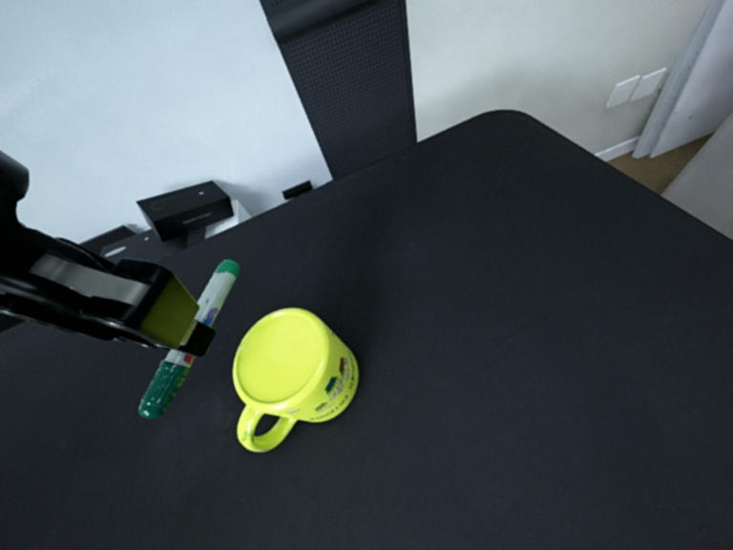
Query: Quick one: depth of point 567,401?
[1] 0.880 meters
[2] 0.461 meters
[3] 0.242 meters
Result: 3
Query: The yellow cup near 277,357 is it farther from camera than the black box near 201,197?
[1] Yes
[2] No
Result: 2
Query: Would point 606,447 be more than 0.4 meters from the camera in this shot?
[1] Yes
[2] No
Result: 2
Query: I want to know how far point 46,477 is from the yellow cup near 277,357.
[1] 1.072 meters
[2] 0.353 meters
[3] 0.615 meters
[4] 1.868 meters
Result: 2
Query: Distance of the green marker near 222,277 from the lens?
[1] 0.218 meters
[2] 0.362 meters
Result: 1
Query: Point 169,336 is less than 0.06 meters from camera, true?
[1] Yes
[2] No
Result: 2
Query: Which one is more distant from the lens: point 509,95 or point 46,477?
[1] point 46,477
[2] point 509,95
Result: 2
